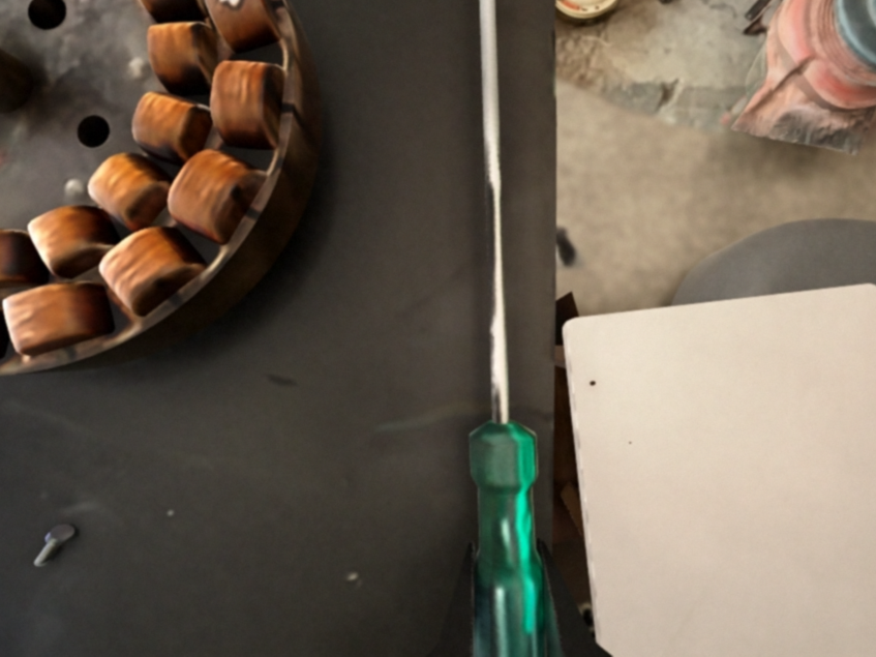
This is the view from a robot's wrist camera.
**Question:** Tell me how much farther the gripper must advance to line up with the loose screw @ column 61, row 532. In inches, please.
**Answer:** Approx. 0.5 in

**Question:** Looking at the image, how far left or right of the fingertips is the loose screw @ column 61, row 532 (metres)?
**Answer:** Left by 0.148 m

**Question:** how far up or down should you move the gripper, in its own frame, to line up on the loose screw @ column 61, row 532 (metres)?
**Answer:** Down by 0.012 m

